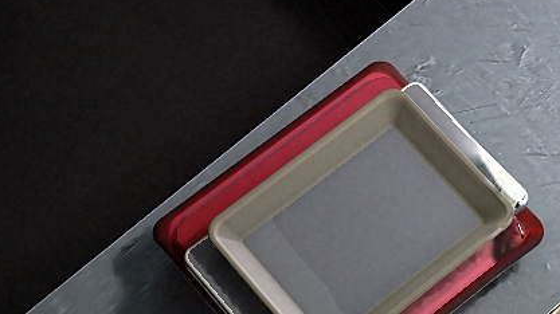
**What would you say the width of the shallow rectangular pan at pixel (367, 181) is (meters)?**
0.27 m.

